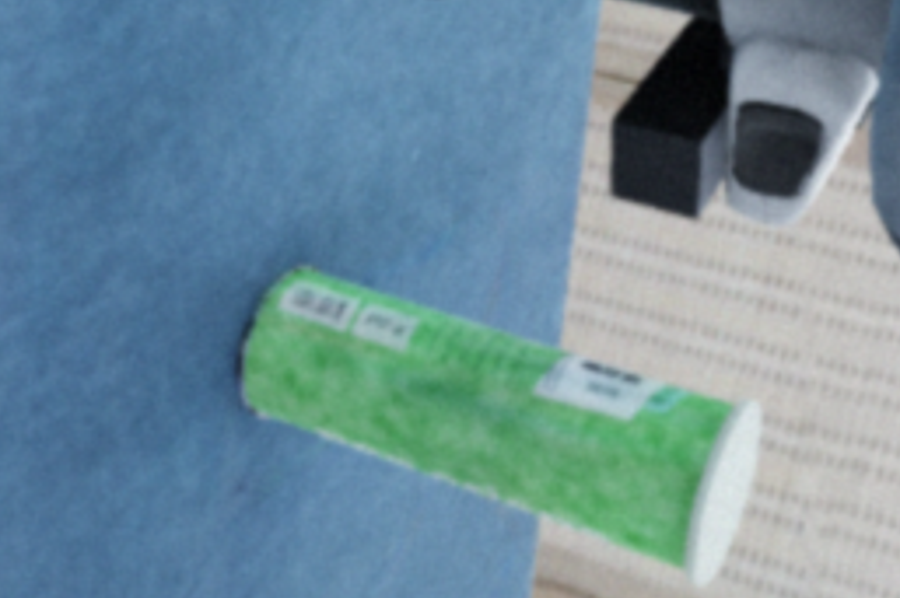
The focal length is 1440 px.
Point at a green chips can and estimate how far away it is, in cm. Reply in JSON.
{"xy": [558, 410], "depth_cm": 53.4}
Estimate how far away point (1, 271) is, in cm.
45.3
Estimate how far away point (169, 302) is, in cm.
53.8
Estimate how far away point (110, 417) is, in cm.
52.2
